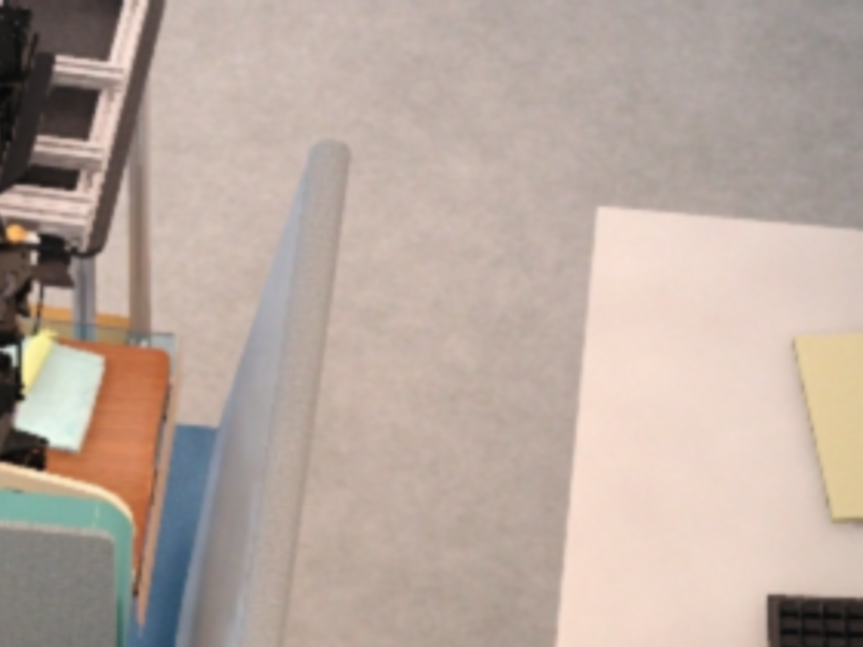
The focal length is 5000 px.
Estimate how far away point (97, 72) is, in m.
4.768
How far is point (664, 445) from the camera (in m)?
4.434
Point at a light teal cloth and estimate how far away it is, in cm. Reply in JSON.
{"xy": [66, 374], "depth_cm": 452.4}
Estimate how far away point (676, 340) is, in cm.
451.1
